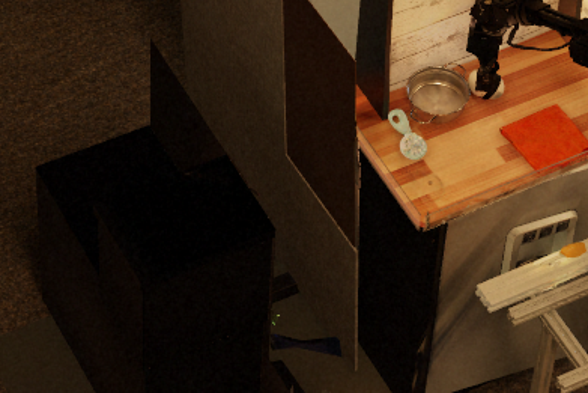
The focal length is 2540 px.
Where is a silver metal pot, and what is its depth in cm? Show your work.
Location: (445, 98)
Endpoints: (409, 99), (470, 89)
Apparent size = √((470 - 409)² + (99 - 89)²) = 62 px
Real size ≈ 9.3 cm
Depth = focal length · real size / apparent size = 2540 · 9.3 / 62 = 381.0 cm
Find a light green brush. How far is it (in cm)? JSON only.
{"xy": [409, 151], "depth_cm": 369.8}
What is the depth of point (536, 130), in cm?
374.0
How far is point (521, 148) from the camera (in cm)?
371.5
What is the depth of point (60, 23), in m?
4.57
